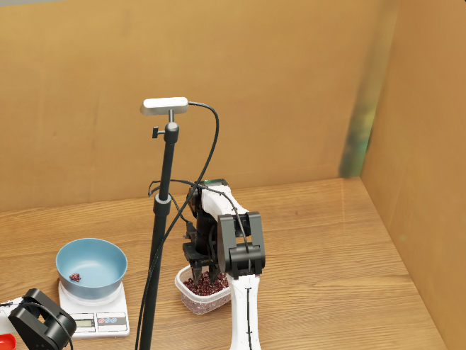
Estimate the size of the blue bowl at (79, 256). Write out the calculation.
Physical size ≈ 16.3 cm
Edges: (56, 268), (126, 268)
Size in pixels = 126 − 56 = 70 px
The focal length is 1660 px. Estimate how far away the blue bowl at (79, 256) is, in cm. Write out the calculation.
Depth = focal length × physical size / size in pixels = 1660 × 16.3 / 70 = 386.5 cm
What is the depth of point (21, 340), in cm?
382.0
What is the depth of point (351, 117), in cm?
424.8
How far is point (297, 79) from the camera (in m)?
4.106
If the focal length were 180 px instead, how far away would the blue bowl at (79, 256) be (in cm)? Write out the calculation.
Depth = focal length × physical size / size in pixels = 180 × 16.3 / 70 = 41.9 cm
